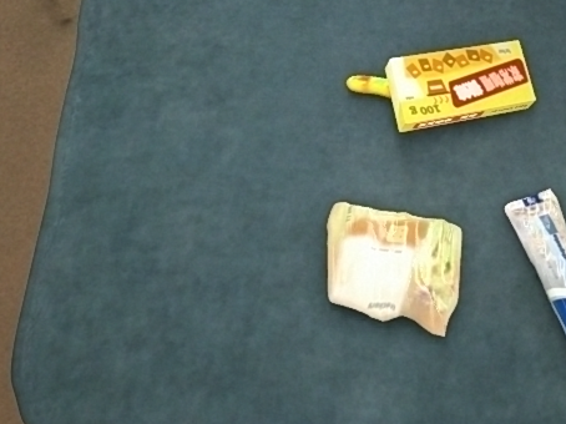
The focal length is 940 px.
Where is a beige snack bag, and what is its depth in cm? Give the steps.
Location: (368, 253)
Endpoints: (328, 255), (458, 281)
Size in pixels = sqrt((458 - 328)^2 + (281 - 255)^2) = 133 px
Real size ≈ 13.1 cm
Distance = focal length * real size / size in pixels = 940 * 13.1 / 133 = 92.6 cm
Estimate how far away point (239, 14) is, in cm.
105.3
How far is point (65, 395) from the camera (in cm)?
89.9
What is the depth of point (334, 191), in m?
0.975
